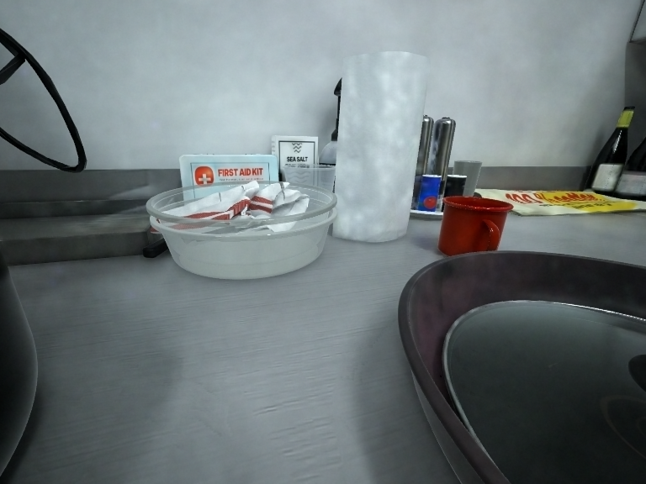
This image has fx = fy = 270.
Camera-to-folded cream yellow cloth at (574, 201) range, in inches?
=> 32.4 inches
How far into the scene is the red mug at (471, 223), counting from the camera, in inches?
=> 15.2 inches
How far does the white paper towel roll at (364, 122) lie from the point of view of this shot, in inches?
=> 16.3 inches
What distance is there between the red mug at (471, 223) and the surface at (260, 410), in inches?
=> 13.8 inches
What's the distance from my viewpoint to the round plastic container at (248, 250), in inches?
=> 11.9 inches
